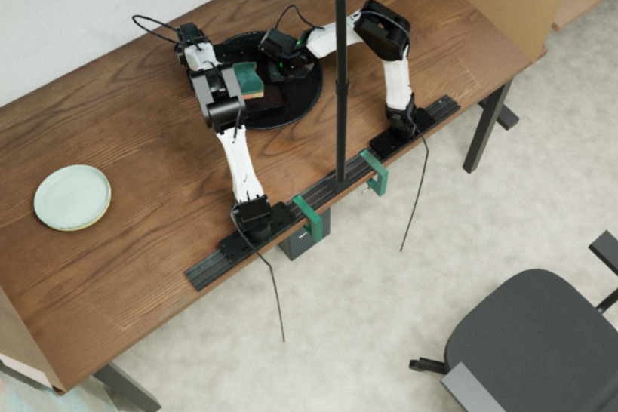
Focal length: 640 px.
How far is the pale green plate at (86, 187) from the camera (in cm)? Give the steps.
Real size ≈ 17.9 cm
Edges: (34, 196), (108, 196)
Size in the image = 108 - 34 = 74 px
Distance = focal length · real size / size in the image = 640 · 17.9 / 74 = 154.8 cm
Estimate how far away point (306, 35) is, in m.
1.614
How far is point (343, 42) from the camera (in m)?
1.235
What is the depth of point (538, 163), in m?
2.730
